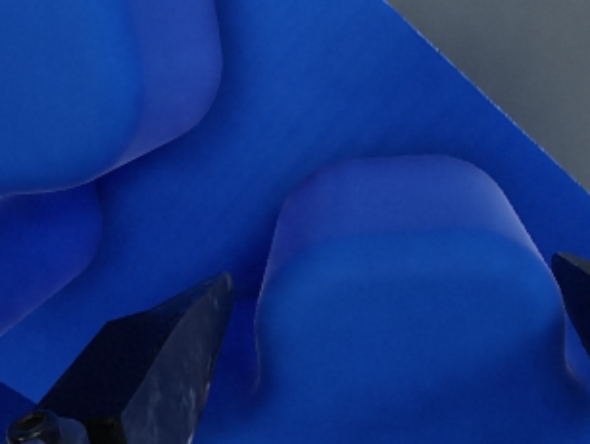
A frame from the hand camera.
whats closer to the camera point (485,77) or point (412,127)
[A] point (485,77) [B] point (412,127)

B

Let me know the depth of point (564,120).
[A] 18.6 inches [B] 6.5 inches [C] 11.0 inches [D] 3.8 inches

C

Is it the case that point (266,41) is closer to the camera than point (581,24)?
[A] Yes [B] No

A

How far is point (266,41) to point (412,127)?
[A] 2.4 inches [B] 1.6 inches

B

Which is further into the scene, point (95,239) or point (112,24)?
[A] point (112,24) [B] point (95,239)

B

